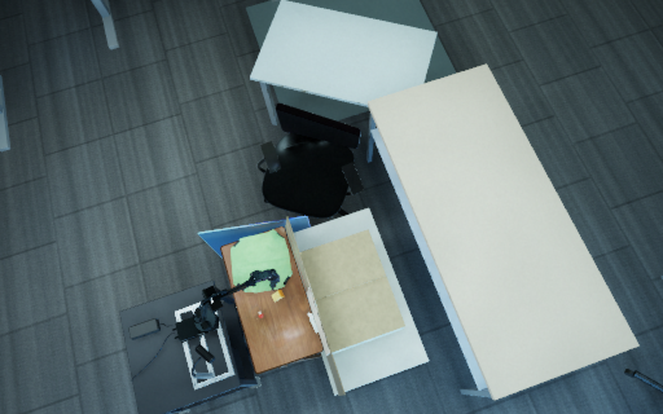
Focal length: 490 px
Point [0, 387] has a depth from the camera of 9.6 feet.
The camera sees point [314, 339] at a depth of 7.4 feet.
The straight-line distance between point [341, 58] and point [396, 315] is 5.1 feet.
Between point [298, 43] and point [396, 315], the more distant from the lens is point [298, 43].
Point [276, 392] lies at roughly 9.4 feet from the camera.
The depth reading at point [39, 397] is 9.5 feet.
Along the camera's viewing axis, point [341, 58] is 9.5 feet out.
